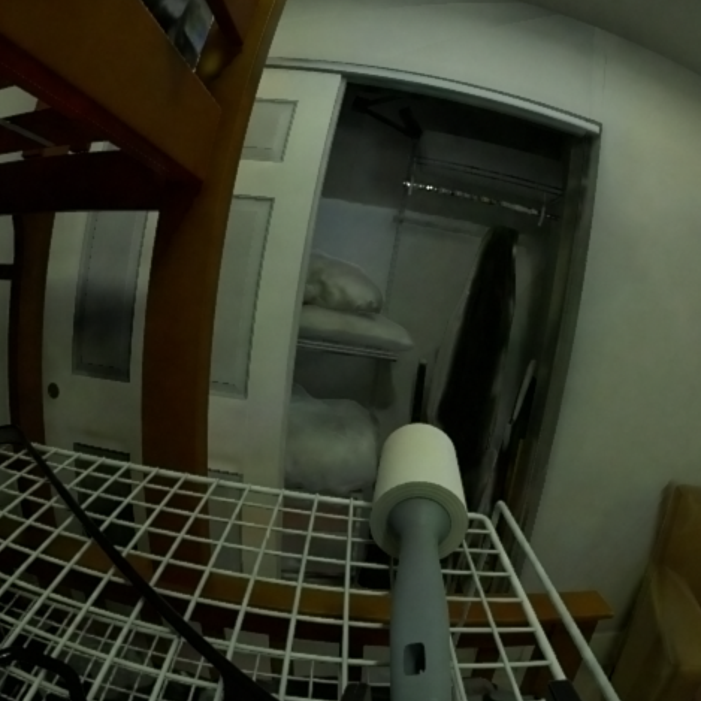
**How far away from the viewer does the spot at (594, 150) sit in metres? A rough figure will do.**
I'd estimate 1.17 m.

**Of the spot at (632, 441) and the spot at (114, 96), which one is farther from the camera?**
The spot at (632, 441) lies farther out.

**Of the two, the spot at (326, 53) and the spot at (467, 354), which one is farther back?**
The spot at (467, 354) is the more distant one.

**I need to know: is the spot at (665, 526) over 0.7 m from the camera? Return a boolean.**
true

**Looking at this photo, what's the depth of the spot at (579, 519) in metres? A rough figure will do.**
1.28 m, roughly.

